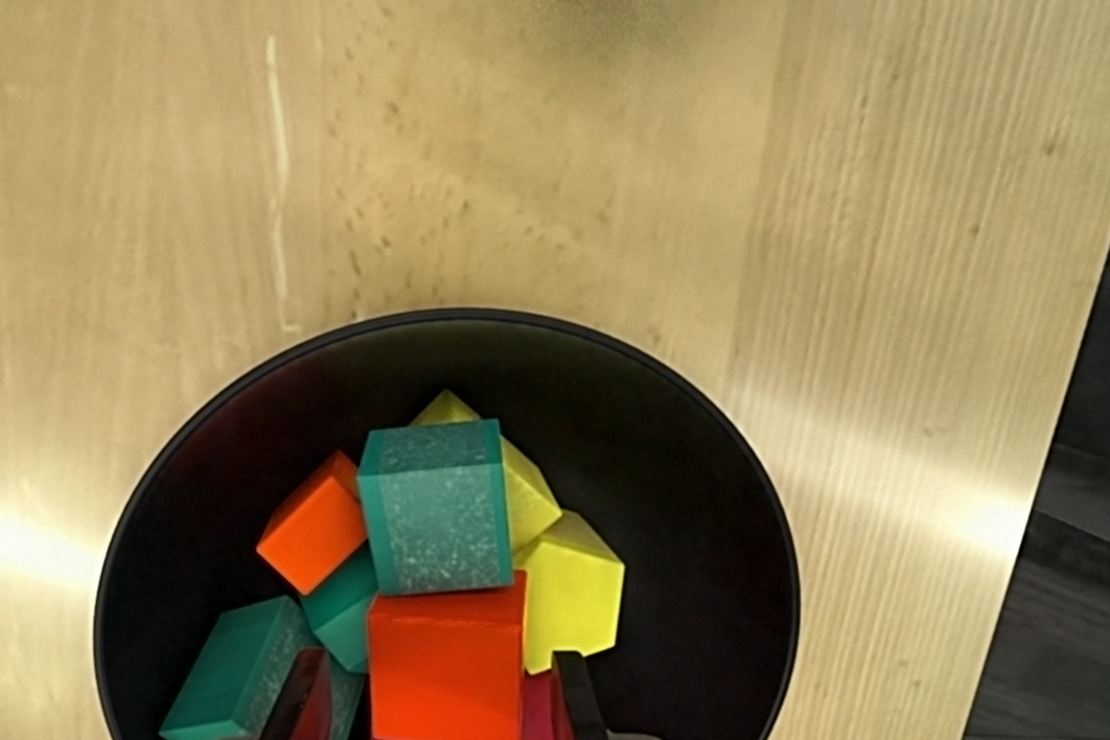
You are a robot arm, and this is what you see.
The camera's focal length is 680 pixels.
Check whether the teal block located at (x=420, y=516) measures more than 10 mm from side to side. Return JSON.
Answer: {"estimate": true}
